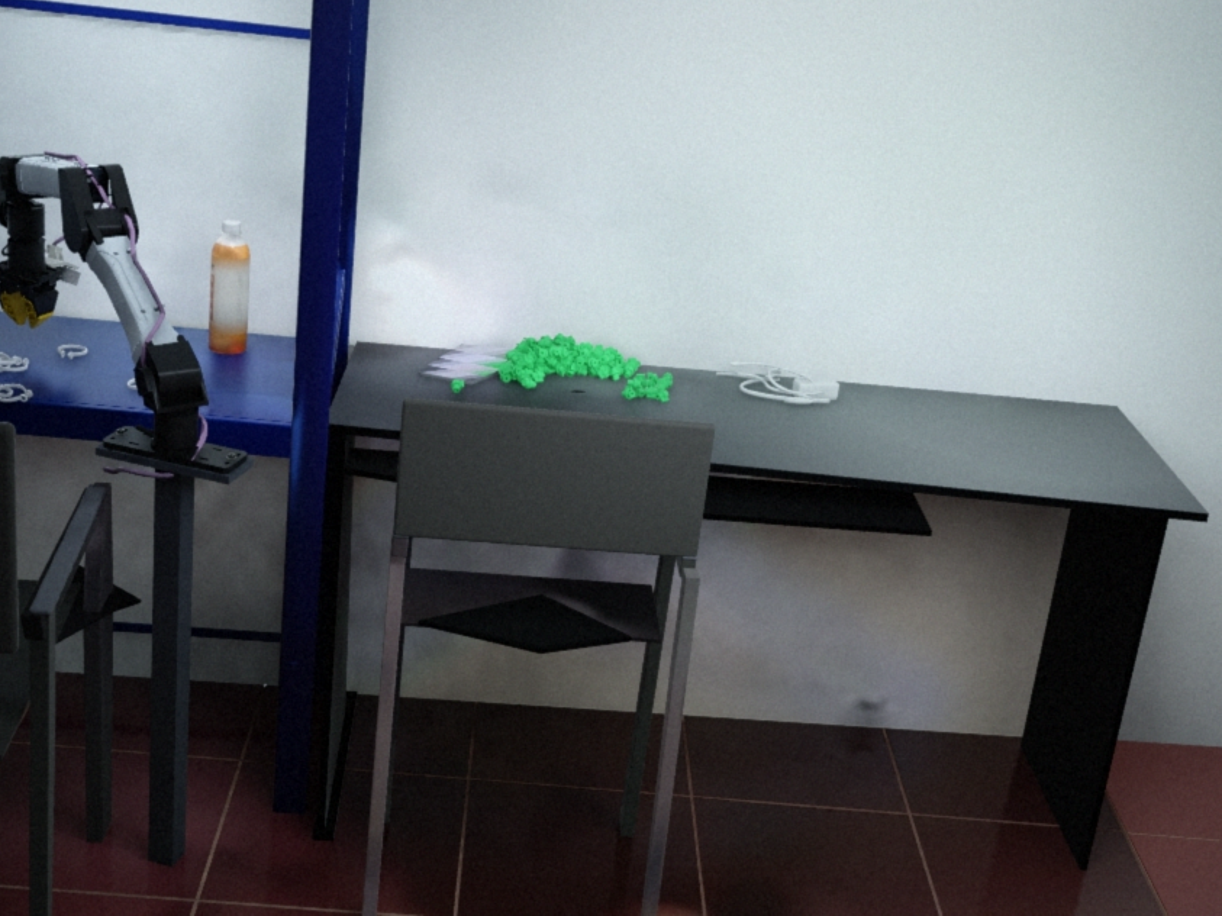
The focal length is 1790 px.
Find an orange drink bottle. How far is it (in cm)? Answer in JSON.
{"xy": [231, 251], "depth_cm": 292.6}
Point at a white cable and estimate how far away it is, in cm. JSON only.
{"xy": [821, 393], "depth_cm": 311.1}
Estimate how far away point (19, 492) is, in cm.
318.4
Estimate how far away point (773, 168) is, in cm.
306.8
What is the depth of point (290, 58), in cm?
293.1
